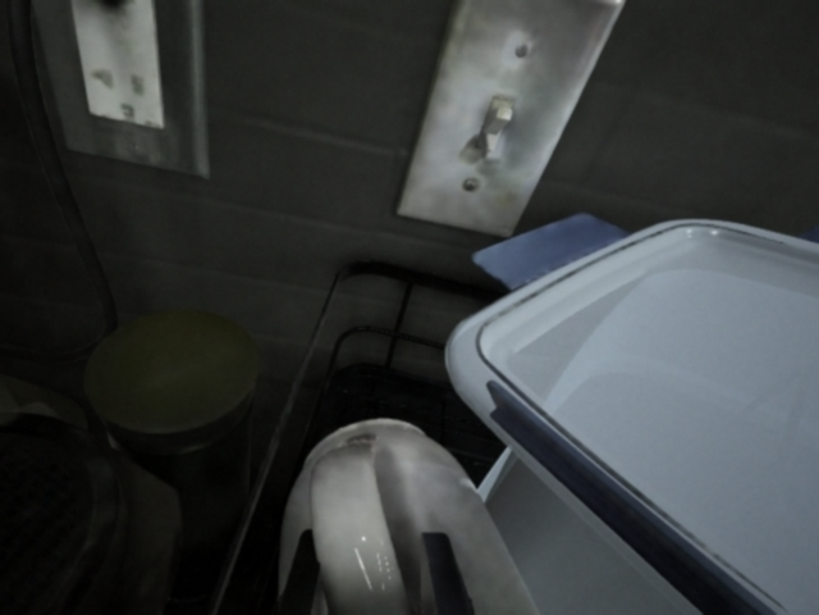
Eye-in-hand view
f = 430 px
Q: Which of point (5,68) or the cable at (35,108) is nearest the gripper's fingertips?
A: The cable at (35,108), it's closer.
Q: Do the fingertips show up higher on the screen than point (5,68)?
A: No.
